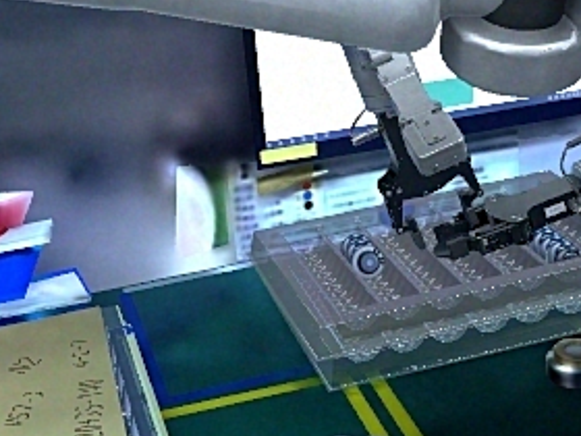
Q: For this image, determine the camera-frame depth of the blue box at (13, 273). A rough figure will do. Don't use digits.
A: One hundred thirty-one centimetres.
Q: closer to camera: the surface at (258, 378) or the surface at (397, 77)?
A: The surface at (397, 77).
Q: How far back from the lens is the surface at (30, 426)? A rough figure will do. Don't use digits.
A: One hundred four centimetres.
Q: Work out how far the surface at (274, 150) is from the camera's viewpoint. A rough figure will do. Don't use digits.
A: One hundred forty-three centimetres.
